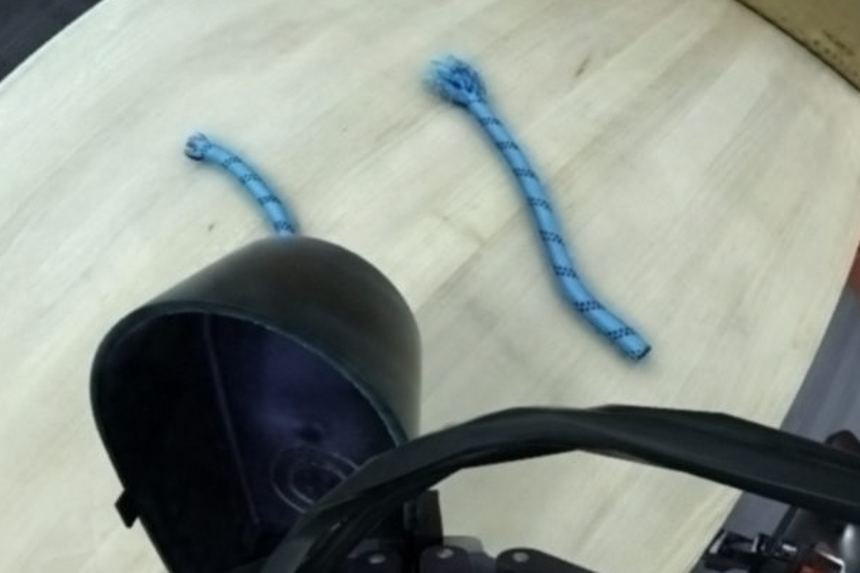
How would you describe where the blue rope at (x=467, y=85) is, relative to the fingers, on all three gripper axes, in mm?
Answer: Roughly 41mm to the right, 229mm up and 232mm forward.
